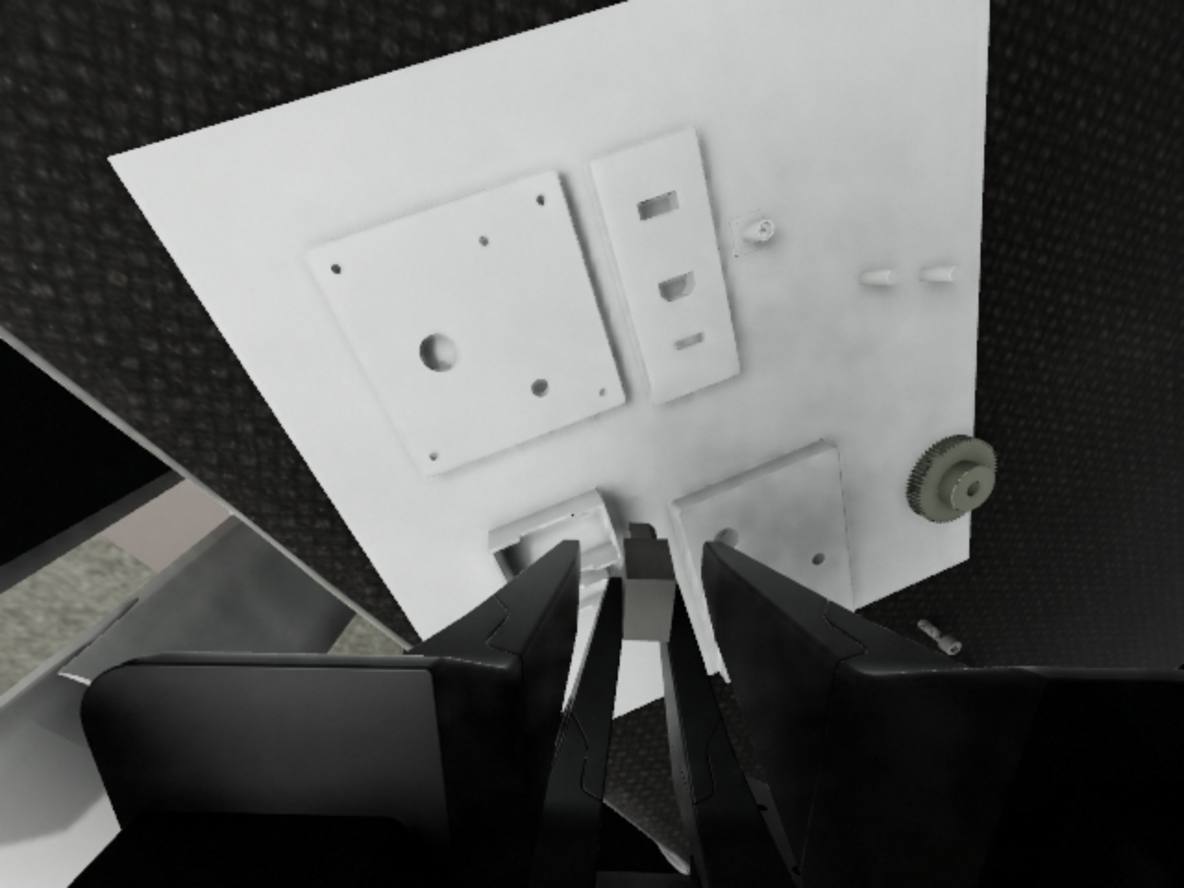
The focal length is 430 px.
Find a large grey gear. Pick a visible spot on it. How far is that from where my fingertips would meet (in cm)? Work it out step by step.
Where the fingertips would meet: pixel (641, 562), depth: about 10.7 cm
Large grey gear: pixel (938, 474), depth: about 28.7 cm
Ahead = object depth - fingertip depth = 28.7 - 10.7 = 18.0 cm
Right of the fingertips: about 21.8 cm
Down from the fingertips: about -0.9 cm
Straight-line distance = sqrt(ahead^2 + right^2 + down^2) = sqrt(18.0^2 + 21.8^2 + (-0.9)^2) = 28.3 cm
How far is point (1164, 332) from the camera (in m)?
0.311
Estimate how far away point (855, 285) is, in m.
0.240
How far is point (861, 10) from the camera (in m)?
0.195
